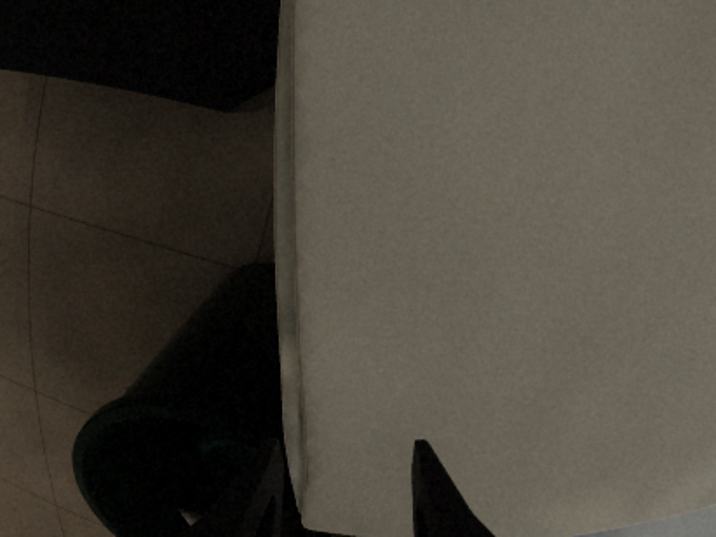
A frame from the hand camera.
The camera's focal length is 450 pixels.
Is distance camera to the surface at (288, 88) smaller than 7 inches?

Yes

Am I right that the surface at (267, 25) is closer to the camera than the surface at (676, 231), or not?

No

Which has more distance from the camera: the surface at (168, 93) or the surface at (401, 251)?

The surface at (168, 93)

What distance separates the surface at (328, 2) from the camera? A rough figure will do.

~5 inches

